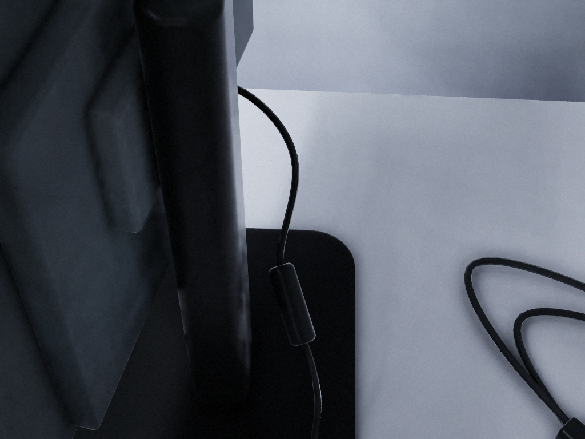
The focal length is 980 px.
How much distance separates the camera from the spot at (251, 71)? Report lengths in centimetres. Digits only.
85.3

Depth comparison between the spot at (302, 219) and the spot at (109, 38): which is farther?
spot at (302, 219)

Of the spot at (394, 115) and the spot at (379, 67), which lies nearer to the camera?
spot at (394, 115)

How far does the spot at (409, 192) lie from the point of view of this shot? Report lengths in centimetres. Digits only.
68.0

